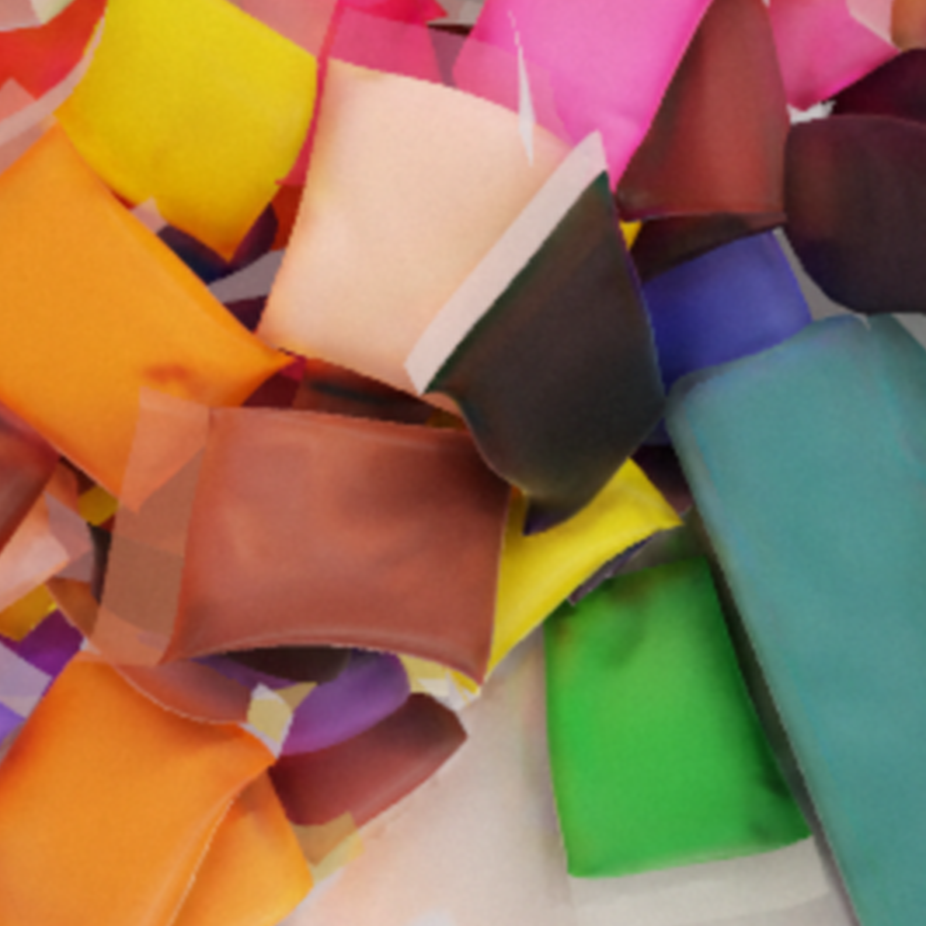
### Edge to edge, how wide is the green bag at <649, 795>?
4.6 cm

